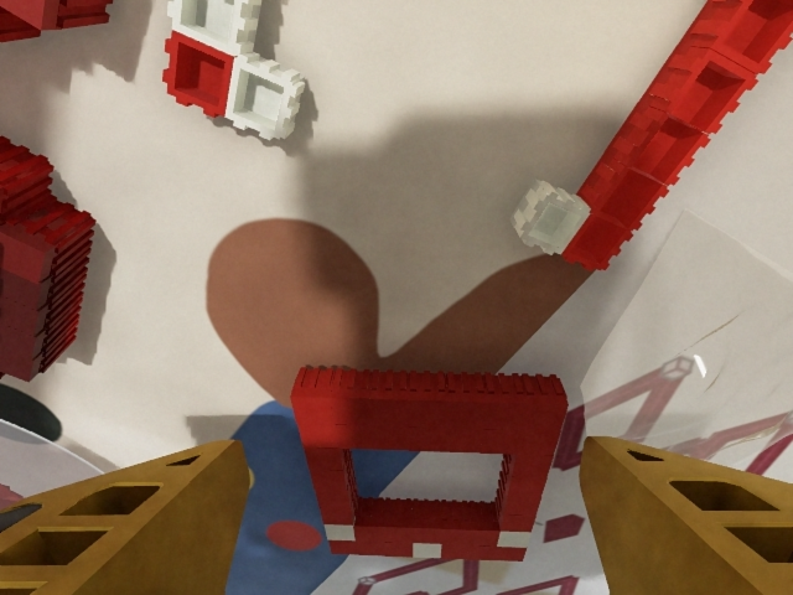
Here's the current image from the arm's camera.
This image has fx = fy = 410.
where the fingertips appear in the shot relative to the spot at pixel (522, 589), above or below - above
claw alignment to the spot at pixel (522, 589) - right by 4.3cm / down by 9.5cm
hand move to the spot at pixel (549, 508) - right by 4.2cm / down by 4.0cm / forward by 1.8cm
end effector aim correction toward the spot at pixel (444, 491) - right by 1.0cm / down by 3.2cm
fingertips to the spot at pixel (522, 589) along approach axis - 2.8cm
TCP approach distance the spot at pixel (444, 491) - 1.7cm
